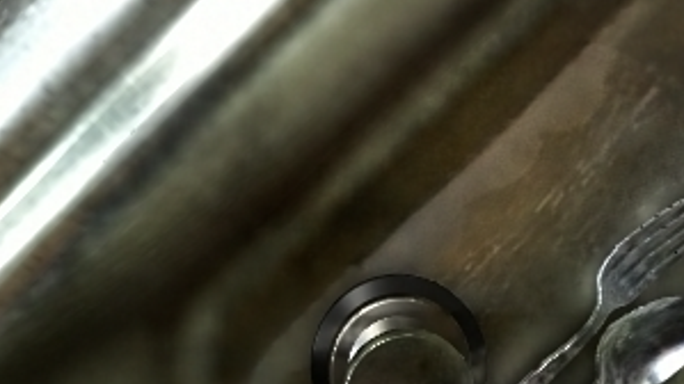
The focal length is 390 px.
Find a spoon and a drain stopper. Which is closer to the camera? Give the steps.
Spoon: pixel (655, 353), depth: about 18.5 cm
Drain stopper: pixel (417, 357), depth: about 14.8 cm
Compare the depths: 14.8 < 18.5
Closer: drain stopper
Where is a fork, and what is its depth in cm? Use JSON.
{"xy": [616, 291], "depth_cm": 18.2}
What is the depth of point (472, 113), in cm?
18.5
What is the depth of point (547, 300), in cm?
18.8
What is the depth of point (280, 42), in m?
0.061
